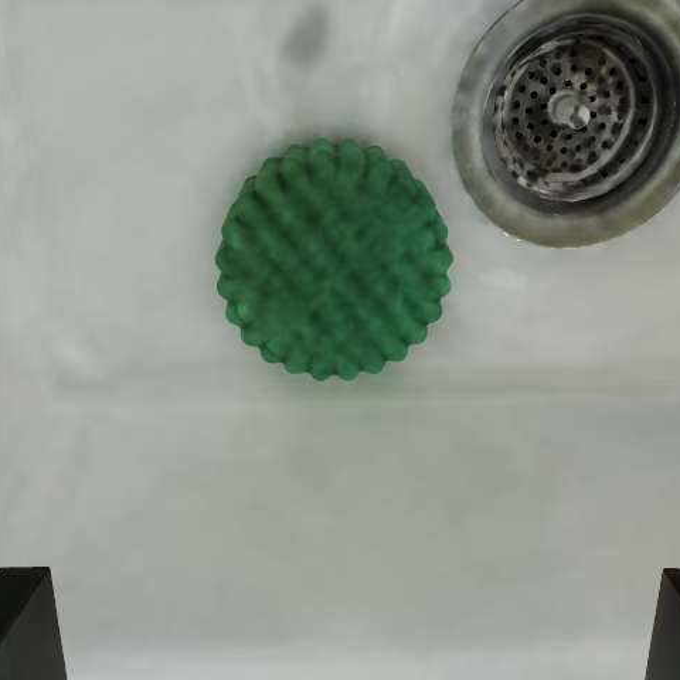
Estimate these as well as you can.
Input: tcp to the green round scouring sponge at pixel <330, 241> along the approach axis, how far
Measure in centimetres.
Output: 18.8
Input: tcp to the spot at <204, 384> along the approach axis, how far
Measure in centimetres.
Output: 22.8
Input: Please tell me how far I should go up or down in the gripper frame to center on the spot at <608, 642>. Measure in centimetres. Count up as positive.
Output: -9.3
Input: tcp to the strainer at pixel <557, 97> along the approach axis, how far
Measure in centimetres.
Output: 26.4
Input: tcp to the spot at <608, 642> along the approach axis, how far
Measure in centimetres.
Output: 8.8
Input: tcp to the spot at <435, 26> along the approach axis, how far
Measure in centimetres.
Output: 22.9
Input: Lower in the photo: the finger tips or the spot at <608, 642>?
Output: the spot at <608, 642>
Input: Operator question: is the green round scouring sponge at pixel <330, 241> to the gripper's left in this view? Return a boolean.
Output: true
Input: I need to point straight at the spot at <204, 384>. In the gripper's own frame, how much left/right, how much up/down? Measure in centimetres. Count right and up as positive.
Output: (-7.3, -6.5)
